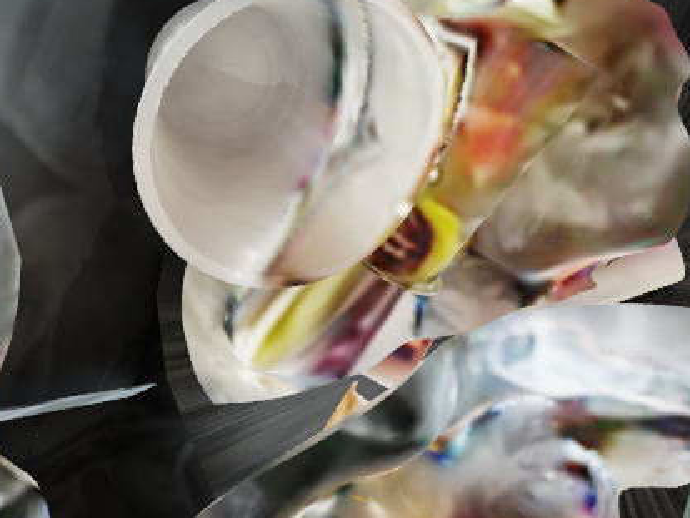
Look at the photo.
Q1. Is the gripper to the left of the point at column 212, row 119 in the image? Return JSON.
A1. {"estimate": false}

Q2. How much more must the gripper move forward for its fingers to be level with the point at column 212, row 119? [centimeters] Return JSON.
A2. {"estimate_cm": 17.8}

